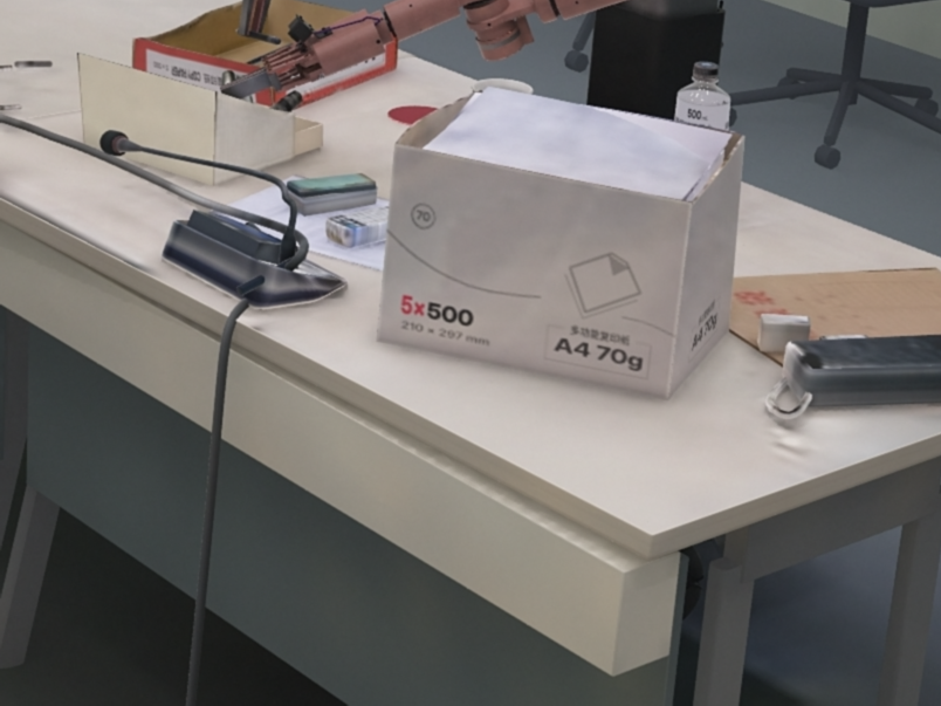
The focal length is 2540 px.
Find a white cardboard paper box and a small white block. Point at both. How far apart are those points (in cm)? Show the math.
White cardboard paper box: pixel (591, 281), depth ≈ 258.8 cm
Small white block: pixel (783, 327), depth ≈ 274.0 cm
Difference in the image plane ≈ 21.2 cm
Depth difference = 274.0 - 258.8 = 15.2 cm
Straight-line distance = √(difference in the image plane² + depth difference²) = √(21.2² + 15.2²) = 26.1 cm
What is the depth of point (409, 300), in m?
2.664
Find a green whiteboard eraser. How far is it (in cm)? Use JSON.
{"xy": [311, 191], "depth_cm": 303.4}
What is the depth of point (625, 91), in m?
3.614
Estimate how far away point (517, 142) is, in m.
2.690
